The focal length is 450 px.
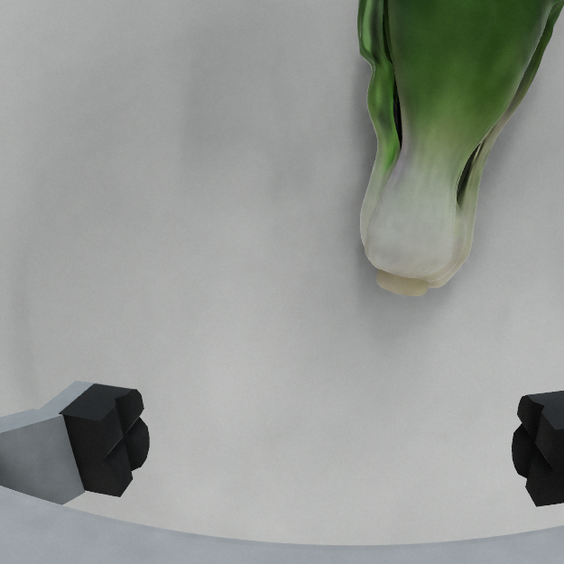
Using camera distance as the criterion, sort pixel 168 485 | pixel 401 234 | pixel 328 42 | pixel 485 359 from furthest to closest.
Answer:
pixel 168 485 > pixel 485 359 > pixel 328 42 > pixel 401 234

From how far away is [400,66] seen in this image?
0.456 feet

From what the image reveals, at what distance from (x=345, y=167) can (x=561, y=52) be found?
0.120m

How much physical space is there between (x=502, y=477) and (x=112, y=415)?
225 millimetres

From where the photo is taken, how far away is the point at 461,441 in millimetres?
214

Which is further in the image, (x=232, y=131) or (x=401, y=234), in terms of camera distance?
(x=232, y=131)

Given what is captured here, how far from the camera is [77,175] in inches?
8.11

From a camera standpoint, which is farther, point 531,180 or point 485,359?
point 485,359

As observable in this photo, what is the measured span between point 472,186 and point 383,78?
5.2 cm

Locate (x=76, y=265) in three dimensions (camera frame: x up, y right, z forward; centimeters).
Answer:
(0.7, -10.7, 21.7)

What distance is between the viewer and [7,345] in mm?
237

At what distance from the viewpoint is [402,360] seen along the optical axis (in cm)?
20.6

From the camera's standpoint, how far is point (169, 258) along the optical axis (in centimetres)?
20.9

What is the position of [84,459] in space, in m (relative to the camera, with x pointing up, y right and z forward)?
(-0.034, -0.039, 0.077)

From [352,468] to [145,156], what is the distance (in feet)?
0.620

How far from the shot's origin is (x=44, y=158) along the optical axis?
8.12 inches

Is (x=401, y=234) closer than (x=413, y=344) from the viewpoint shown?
Yes

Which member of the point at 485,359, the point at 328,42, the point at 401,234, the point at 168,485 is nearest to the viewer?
the point at 401,234

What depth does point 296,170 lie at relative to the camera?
0.192m

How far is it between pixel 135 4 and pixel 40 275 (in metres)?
0.148

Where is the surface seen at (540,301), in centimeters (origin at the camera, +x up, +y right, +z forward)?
(-1.1, 12.3, 19.1)

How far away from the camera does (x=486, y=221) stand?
0.186m

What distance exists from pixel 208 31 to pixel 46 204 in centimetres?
12.0
